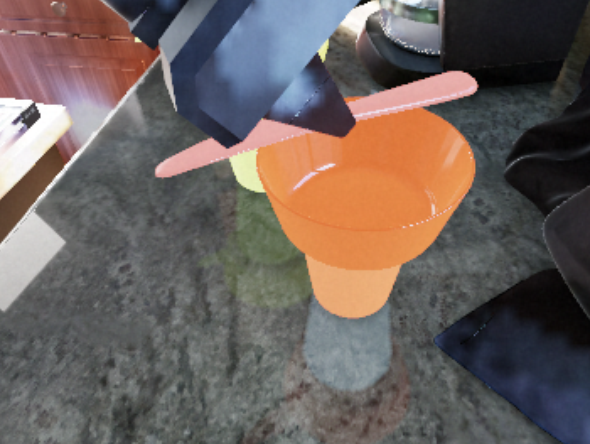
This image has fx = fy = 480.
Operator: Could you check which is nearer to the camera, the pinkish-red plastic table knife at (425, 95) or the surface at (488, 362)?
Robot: the pinkish-red plastic table knife at (425, 95)
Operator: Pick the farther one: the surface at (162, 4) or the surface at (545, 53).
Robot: the surface at (545, 53)
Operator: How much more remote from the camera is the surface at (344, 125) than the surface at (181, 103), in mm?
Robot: 102 millimetres
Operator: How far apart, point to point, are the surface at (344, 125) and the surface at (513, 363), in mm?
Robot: 200 millimetres
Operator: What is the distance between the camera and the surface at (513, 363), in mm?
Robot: 313 millimetres
